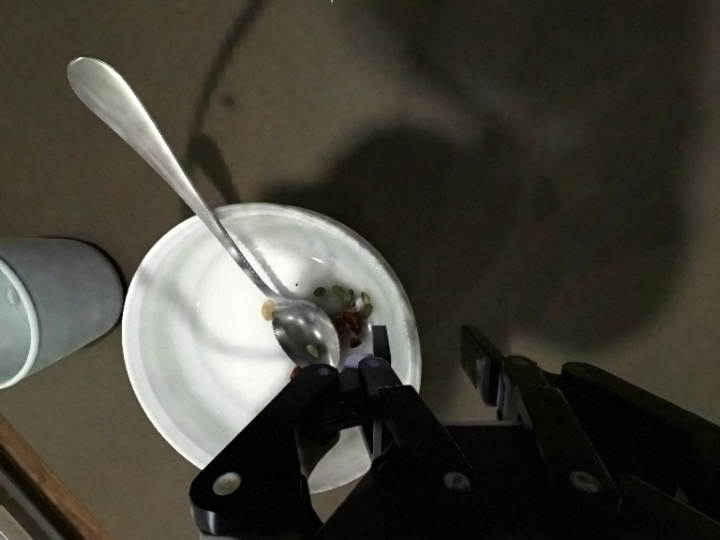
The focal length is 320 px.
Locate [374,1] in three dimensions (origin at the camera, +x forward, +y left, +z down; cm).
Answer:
(19.1, -0.9, -16.0)

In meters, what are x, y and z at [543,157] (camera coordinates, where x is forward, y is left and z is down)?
(0.194, -0.111, -0.069)

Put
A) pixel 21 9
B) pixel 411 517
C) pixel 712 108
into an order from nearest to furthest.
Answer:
pixel 411 517 → pixel 712 108 → pixel 21 9

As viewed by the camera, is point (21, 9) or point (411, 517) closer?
point (411, 517)

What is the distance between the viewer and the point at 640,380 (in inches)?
8.33

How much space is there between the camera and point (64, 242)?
0.731ft

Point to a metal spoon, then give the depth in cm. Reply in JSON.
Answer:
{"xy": [288, 314], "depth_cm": 21.0}

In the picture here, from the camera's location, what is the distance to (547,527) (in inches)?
2.43

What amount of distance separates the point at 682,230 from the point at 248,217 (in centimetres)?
25.7

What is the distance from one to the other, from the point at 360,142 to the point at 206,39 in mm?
120

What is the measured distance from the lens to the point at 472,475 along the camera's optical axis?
0.07 meters

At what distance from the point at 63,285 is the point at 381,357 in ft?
0.67

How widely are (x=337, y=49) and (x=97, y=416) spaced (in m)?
0.35

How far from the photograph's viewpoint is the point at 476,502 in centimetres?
6.0

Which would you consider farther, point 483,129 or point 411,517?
point 483,129

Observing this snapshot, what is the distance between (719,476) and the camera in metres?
0.07

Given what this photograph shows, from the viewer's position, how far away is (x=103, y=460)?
286 millimetres

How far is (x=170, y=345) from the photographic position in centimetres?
20.3
